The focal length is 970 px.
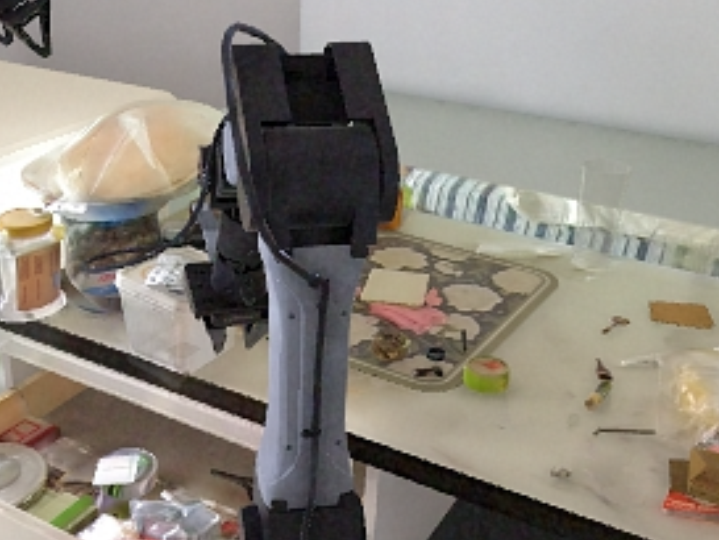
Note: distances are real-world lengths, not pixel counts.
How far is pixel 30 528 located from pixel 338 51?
0.672 m

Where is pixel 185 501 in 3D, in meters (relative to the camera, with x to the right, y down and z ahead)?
(-0.221, 0.296, 1.217)

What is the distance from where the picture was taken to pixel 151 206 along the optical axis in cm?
120.1

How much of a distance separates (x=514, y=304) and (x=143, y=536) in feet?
1.856

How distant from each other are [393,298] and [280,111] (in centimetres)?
71.8

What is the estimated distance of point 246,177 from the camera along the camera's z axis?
51.4 centimetres

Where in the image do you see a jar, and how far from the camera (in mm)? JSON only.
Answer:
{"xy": [35, 233], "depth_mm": 1149}

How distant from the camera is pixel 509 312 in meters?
1.290

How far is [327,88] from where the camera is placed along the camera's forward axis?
628 mm

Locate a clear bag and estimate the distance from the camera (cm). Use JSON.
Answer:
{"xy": [704, 401], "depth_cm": 105.0}

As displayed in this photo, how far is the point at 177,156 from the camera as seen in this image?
1.207 metres

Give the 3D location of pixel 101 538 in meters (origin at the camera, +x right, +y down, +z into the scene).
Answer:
(-0.299, 0.312, 1.099)

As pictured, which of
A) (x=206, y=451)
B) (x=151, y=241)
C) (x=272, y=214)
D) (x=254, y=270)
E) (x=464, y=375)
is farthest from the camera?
(x=206, y=451)

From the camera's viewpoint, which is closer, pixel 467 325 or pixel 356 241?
pixel 356 241

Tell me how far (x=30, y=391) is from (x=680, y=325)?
882mm

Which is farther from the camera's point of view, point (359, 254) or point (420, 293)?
point (420, 293)

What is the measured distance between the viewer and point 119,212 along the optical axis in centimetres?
117.3

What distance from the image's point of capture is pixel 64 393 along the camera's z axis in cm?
140.0

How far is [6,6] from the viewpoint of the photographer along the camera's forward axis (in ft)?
3.997
